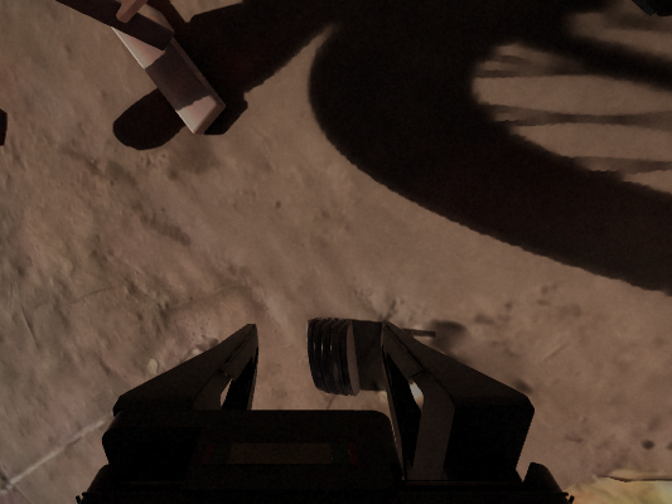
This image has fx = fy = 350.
- the dark ribbed cylinder at <327, 353> z-depth: 11.6 inches
- pixel <230, 397> range from camera: 5.6 inches
- camera range to the brown stool at <156, 58>: 11.7 inches
- the brown stool at <156, 58> / the dark ribbed cylinder at <327, 353> distance: 11.6 inches
- lens-to-pixel <86, 498> distance: 2.6 inches
- pixel <531, 498> z-depth: 2.8 inches
- line length pixel <275, 411> to pixel <511, 441>: 2.5 inches
